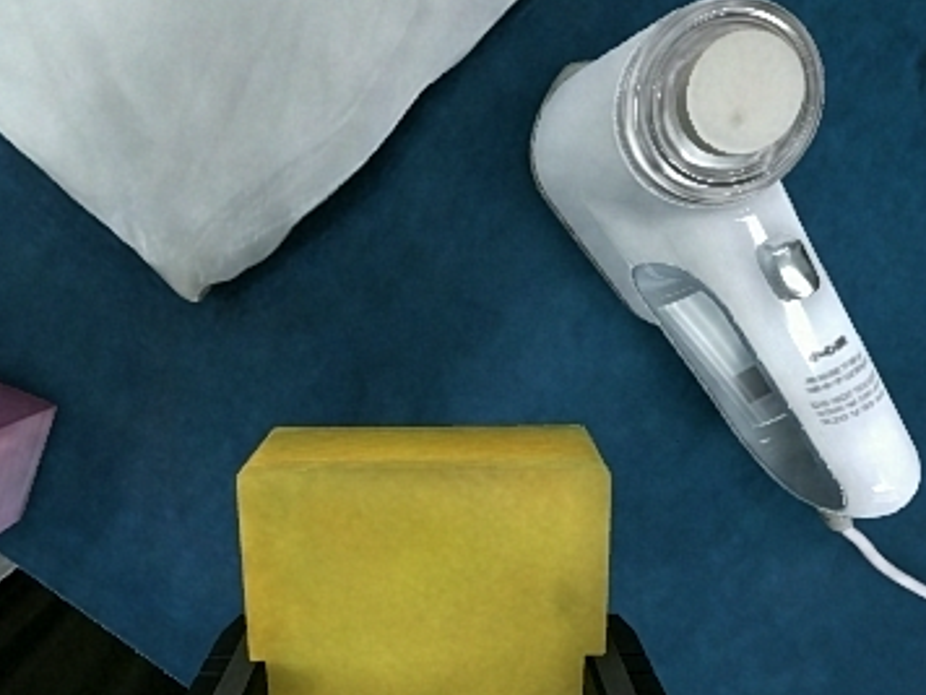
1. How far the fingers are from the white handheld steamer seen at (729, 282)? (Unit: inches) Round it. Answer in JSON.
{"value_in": 5}
